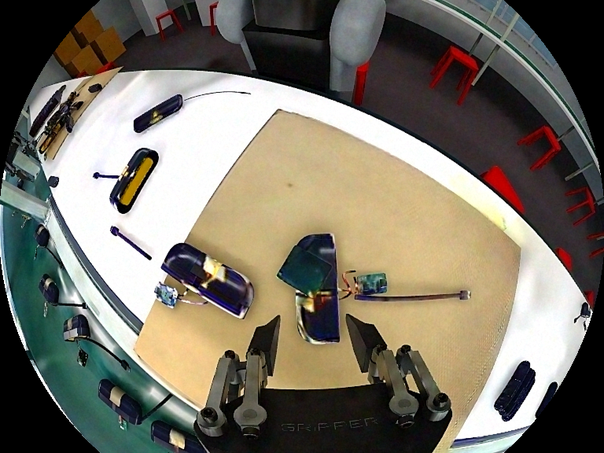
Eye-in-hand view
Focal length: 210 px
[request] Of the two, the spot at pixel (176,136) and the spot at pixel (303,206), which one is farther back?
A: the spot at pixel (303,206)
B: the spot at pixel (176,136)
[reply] B
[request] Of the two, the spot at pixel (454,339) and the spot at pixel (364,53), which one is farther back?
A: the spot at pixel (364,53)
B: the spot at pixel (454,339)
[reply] A
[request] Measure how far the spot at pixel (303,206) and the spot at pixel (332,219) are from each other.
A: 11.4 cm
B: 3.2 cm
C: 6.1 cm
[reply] B
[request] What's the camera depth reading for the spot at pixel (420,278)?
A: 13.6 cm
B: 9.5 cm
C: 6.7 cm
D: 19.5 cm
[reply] D
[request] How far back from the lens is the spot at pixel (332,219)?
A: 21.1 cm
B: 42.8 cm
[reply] A
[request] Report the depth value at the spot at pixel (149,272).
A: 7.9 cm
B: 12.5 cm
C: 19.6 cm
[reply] C
